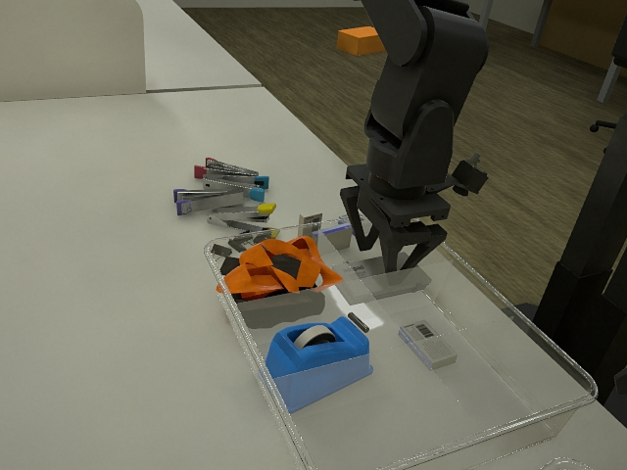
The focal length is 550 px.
Prompt: Which has the larger distance to the camera, the surface at 506,289 or the yellow tipped stapler at 218,214?
[A] the surface at 506,289
[B] the yellow tipped stapler at 218,214
Response: [A] the surface at 506,289

Prompt: distance from camera to the purple tipped stapler at 185,206?
[A] 27.8 inches
[B] 11.5 inches
[C] 17.9 inches
Response: [A] 27.8 inches

Prompt: Not the pixel distance, the real one: how far is the blue tipped stapler at 252,188 from the purple tipped stapler at 185,206?
[A] 3.9 inches
[B] 2.4 inches
Response: [A] 3.9 inches

Prompt: Measure how far the surface at 506,289 and the yellow tipped stapler at 218,214 are from each other.
[A] 58.0 inches
[B] 104.9 inches
Response: [A] 58.0 inches

Prompt: Looking at this photo, is the blue tipped stapler at 252,188 farther from the camera than the surface at 1,236?
[A] No
[B] Yes
Response: [B] Yes

Prompt: Depth reading at the surface at 188,298?
[A] 10.4 inches
[B] 4.8 inches
[C] 22.7 inches
Response: [C] 22.7 inches

